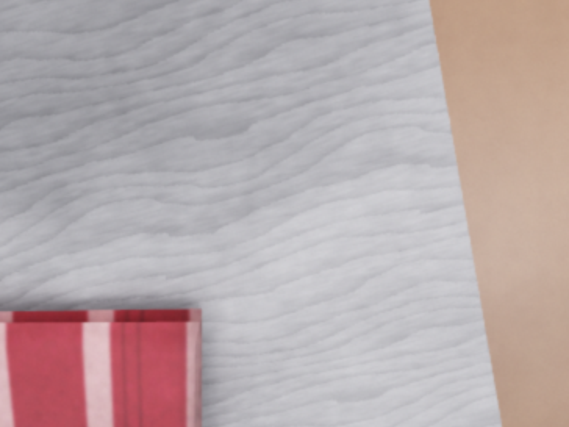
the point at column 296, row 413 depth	17.0 cm
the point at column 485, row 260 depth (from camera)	24.9 cm
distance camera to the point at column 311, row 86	14.2 cm
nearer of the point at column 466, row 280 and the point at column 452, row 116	the point at column 466, row 280
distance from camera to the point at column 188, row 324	14.9 cm
